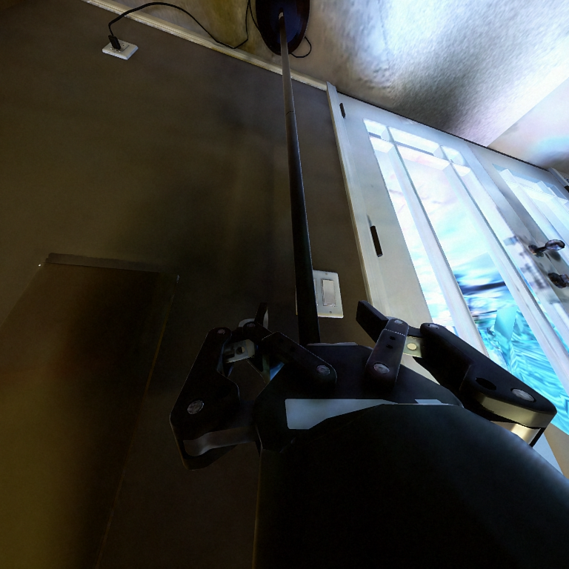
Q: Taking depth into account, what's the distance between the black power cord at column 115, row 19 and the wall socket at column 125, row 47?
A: about 51 mm
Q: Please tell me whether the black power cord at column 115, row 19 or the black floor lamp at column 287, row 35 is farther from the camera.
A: the black floor lamp
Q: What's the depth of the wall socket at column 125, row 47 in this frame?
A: about 574 mm
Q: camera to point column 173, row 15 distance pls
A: about 695 mm
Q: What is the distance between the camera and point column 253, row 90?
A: about 680 mm
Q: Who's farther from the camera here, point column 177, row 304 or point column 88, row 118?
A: point column 88, row 118
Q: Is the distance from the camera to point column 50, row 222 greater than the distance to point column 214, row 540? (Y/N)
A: Y
